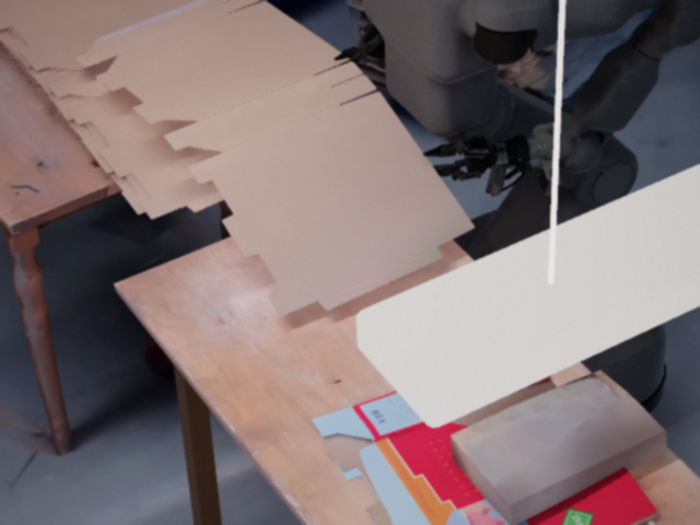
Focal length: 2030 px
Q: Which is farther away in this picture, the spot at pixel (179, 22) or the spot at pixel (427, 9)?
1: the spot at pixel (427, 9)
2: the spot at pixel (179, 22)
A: 2
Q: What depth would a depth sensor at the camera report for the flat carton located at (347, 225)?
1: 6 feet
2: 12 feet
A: 2
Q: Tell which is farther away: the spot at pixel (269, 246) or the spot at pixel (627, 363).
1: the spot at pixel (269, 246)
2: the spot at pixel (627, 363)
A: 2
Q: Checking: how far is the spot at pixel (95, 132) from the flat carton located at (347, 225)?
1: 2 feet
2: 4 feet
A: 1
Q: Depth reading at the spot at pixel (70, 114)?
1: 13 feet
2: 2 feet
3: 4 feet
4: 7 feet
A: 1
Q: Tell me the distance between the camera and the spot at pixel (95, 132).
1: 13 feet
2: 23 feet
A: 1
